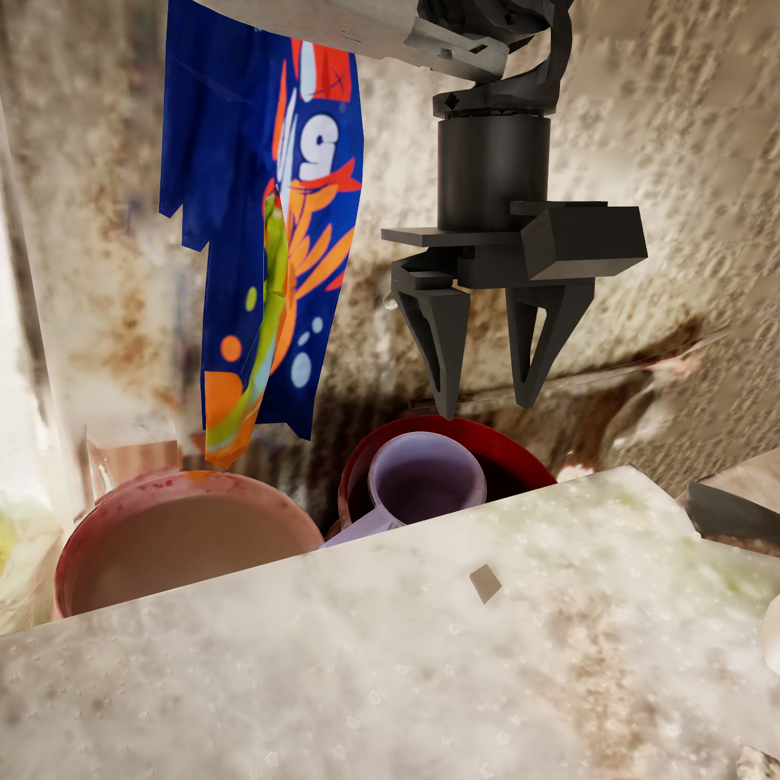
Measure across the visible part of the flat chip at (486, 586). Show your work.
True size ~ 1.9 cm
Edge pixels: (476, 570), (493, 595)
Size in the image = sqrt((493 - 476)**2 + (595 - 570)**2) = 30 px
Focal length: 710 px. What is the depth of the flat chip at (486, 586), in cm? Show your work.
Distance from the camera = focal length * true size / size in the image = 710 * 1.9 / 30 = 45.0 cm
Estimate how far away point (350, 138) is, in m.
0.75
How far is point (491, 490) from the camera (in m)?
1.08
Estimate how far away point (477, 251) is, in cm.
34.4
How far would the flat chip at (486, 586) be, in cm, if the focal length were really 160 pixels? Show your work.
Distance from the camera = focal length * true size / size in the image = 160 * 1.9 / 30 = 10.1 cm
